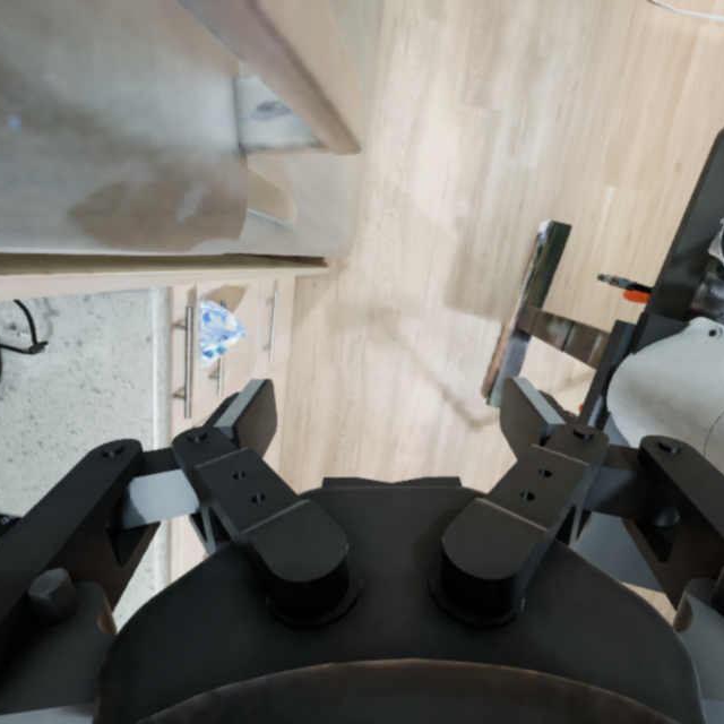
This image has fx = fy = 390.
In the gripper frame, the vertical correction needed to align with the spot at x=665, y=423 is 5 inches down.
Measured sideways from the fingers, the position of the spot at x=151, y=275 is 11 inches left.
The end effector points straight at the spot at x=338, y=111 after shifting 1 inch left and 4 inches up.
